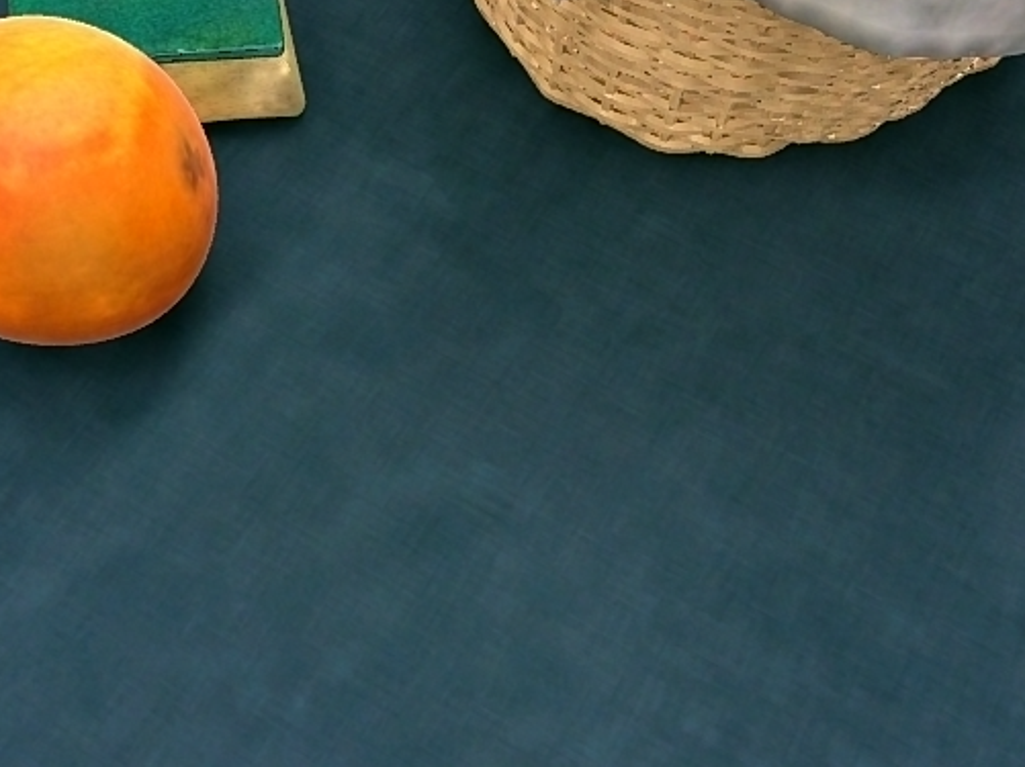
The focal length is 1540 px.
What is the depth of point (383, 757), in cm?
33.0
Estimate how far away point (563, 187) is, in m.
0.412
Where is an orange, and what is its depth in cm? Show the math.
Position in the image: (43, 164)
Edge pixels: (43, 16), (43, 345)
Apparent span = 345 − 16 = 329 px
Real span ≈ 7.2 cm
Depth = focal length × real span ÷ apparent span = 1540 × 7.2 ÷ 329 = 33.7 cm
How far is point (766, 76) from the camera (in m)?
0.383
